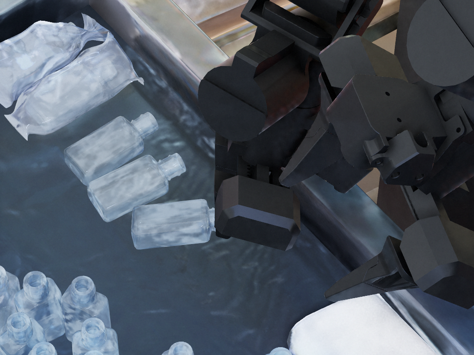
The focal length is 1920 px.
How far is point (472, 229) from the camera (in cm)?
202.4
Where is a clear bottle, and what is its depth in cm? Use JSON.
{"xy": [152, 227], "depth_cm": 152.7}
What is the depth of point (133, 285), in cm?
156.2
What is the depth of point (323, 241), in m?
1.583
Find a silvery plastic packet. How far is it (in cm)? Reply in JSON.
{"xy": [71, 82], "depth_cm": 164.0}
